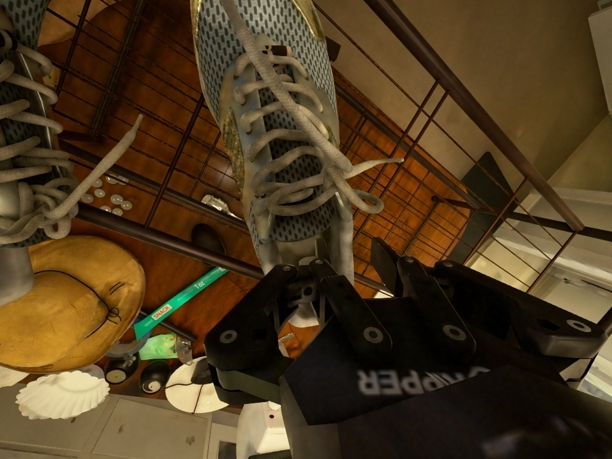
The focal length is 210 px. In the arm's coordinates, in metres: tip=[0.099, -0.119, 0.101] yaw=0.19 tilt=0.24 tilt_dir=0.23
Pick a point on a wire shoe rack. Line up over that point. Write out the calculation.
Wire shoe rack: at (478, 112)
Spot straight below the gripper: (334, 237)
Offset right in the picture ≈ 0.194 m
Offset up in the picture ≈ 0.114 m
Picture right, in the arm's axes = (cos(yaw), sin(yaw)) = (cos(0.19), sin(0.19)) = (0.982, 0.189)
Picture up, in the arm's axes = (-sin(yaw), cos(yaw)) = (-0.189, 0.982)
Move = offset right × picture right + offset up × picture up = 0.194 × (0.982, 0.189) + 0.114 × (-0.189, 0.982) = (0.169, 0.149) m
New position = tip + move = (0.099, -0.119) + (0.169, 0.149) = (0.268, 0.030) m
Distance to move = √(0.169² + 0.149²) = 0.225 m
Lined up to begin with (within 0.02 m)? 0.225 ≥ 0.02, so no
